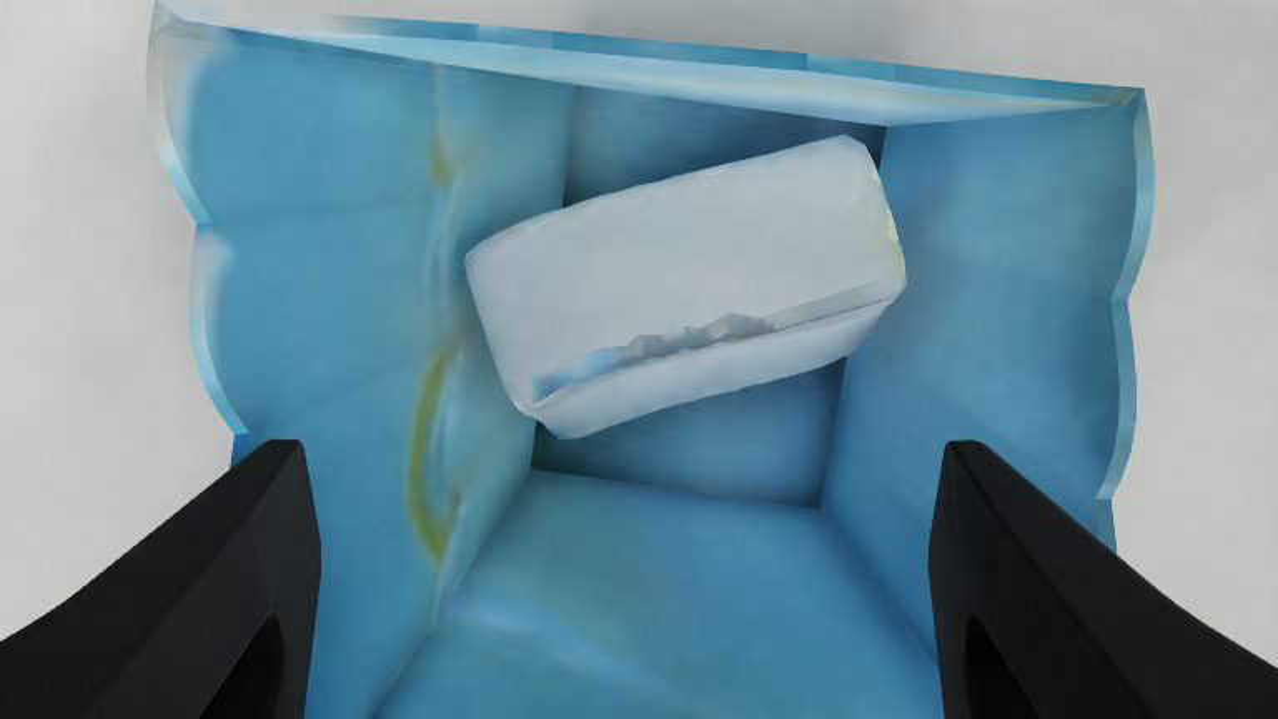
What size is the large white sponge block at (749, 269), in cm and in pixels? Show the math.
Real size ≈ 4.6 cm
Edge pixels: (489, 346), (895, 227)
Apparent size = √((895 − 489)² + (346 − 227)²) = 423 px
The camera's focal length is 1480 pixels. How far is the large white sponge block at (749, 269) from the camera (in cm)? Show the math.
Distance = focal length × real size ÷ apparent size = 1480 × 4.6 ÷ 423 = 16.1 cm
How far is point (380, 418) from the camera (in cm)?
15.9
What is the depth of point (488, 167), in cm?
17.9
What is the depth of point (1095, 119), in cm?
13.2
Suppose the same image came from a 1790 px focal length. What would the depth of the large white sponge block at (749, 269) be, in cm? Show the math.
Distance = focal length × real size ÷ apparent size = 1790 × 4.6 ÷ 423 = 19.5 cm
